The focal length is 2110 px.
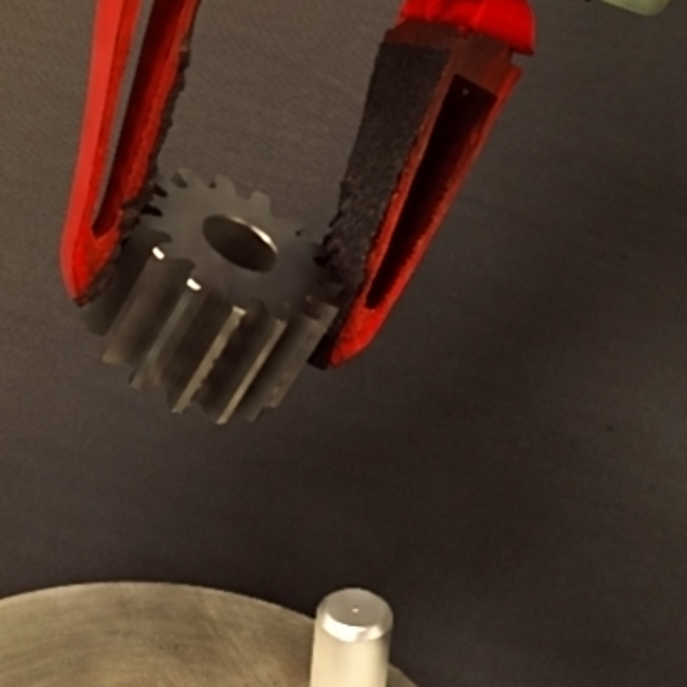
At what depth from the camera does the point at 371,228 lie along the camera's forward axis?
1.266ft

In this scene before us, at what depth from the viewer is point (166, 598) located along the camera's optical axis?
43.4 centimetres

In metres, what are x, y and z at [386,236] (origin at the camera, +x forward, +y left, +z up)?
(0.385, -0.008, 0.019)

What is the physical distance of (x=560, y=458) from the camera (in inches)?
19.46

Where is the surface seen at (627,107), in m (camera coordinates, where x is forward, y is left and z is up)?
(0.631, -0.083, 0.069)

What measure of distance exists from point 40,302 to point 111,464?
0.07 metres

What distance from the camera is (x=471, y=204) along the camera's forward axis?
58.2cm

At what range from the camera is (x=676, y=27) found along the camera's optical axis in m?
0.67

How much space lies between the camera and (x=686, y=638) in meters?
0.45

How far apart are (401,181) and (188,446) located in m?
0.13

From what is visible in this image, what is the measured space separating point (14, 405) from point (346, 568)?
0.308ft

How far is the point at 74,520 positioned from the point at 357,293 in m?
0.11

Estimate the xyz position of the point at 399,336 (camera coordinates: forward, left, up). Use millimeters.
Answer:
(529, -14, 2)

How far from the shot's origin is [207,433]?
0.49m

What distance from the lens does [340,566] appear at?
45.8 cm

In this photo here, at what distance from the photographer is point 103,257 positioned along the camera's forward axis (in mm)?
364
